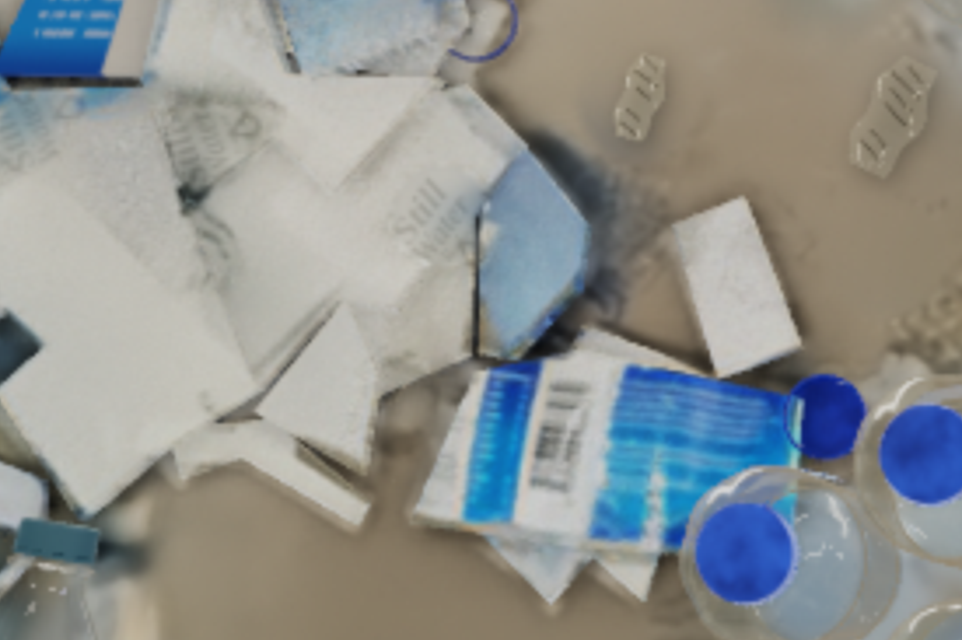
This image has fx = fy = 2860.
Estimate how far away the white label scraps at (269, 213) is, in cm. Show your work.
Physical size ≈ 19.2 cm
Edge pixels: (28, 443), (414, 77)
Size in pixels = √((414 − 28)² + (443 − 77)²) = 532 px
Distance = focal length × physical size ÷ size in pixels = 2860 × 19.2 ÷ 532 = 103.2 cm
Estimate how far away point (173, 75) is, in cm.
105.9
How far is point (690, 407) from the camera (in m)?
1.01
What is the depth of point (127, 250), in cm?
105.0
